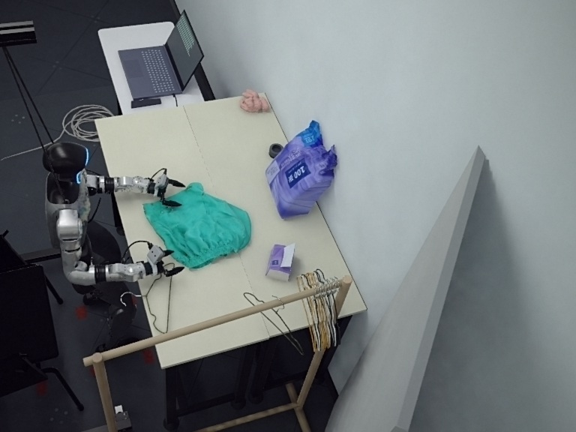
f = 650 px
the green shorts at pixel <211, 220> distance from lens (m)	2.55
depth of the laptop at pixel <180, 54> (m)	3.29
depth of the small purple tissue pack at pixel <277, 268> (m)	2.46
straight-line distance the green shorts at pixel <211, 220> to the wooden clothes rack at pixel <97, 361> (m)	0.83
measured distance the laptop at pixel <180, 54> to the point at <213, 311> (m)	1.50
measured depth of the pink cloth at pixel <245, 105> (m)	2.99
